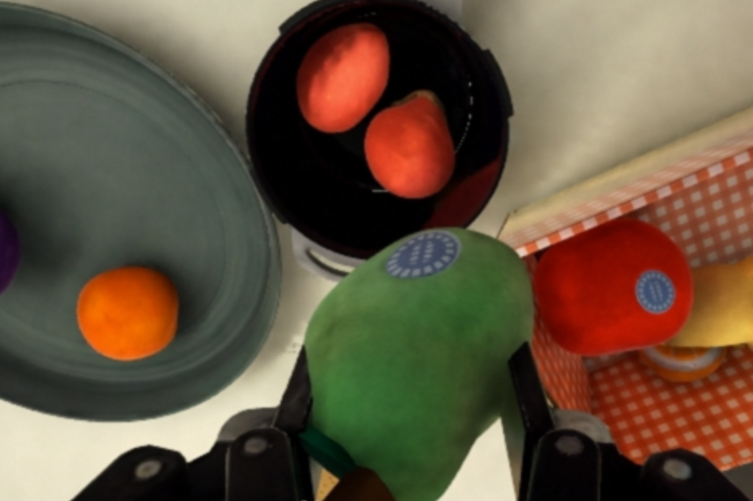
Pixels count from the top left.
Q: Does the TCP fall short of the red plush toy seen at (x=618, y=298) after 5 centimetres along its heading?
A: Yes.
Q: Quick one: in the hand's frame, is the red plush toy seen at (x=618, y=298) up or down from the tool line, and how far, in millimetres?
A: Down by 43 millimetres.
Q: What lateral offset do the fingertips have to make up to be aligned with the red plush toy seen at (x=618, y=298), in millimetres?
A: Right by 99 millimetres.
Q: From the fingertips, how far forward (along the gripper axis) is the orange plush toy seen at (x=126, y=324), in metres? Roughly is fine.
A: Approximately 0.14 metres.
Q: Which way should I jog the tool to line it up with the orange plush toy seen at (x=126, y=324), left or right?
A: Left.
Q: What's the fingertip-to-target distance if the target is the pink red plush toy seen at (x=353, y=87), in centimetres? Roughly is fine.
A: Approximately 16 centimetres.
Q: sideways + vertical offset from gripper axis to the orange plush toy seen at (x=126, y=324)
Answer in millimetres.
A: Left by 165 millimetres, down by 74 millimetres.
